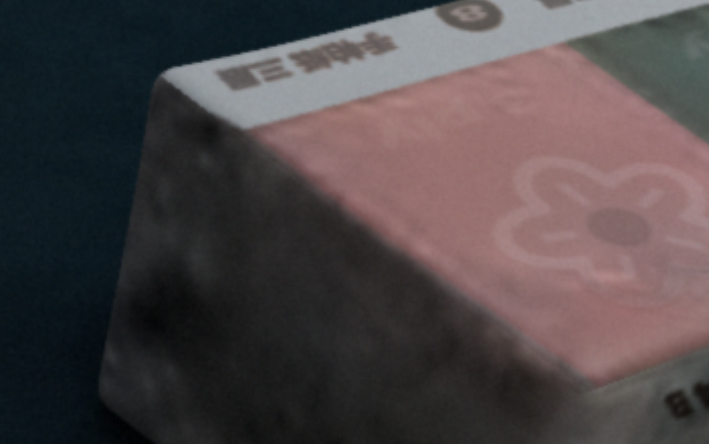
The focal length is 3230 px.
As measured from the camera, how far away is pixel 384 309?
0.358 meters

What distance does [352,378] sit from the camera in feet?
1.195

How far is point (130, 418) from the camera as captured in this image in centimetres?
39.5

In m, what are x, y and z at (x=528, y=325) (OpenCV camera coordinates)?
(0.019, 0.011, 0.345)

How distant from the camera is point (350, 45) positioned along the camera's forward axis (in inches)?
15.44

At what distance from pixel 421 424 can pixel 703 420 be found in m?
0.031

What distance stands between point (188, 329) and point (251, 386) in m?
0.012

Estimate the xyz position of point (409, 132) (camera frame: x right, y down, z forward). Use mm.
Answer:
(6, -10, 378)

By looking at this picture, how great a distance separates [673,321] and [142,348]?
0.072 metres

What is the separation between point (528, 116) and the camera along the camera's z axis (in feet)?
1.266

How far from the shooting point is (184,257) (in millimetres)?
381

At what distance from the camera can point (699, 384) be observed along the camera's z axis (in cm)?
35.0

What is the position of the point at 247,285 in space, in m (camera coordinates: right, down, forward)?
(-0.012, 0.007, 0.374)

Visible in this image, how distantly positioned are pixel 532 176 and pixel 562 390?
42mm

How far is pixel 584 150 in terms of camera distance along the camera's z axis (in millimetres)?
381

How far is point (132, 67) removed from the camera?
47.8cm

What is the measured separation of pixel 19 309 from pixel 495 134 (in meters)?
0.072
